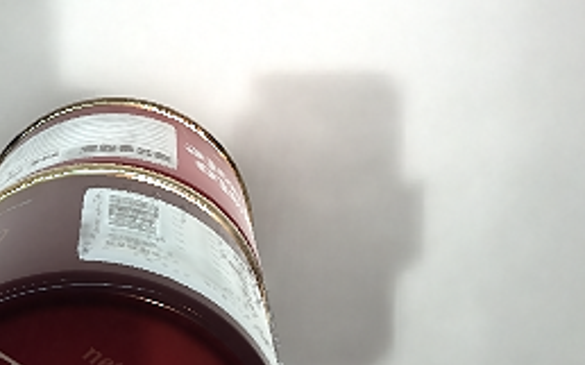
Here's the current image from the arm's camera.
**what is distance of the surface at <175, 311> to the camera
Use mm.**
It's roughly 109mm from the lens.

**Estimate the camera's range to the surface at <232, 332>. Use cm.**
It's about 11.2cm away.

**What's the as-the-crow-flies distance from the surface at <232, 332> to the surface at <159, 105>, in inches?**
They're about 3.0in apart.

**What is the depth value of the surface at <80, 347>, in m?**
It's about 0.110m away.

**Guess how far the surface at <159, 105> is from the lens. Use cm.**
17.8cm or so.

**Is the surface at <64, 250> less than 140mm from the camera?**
yes

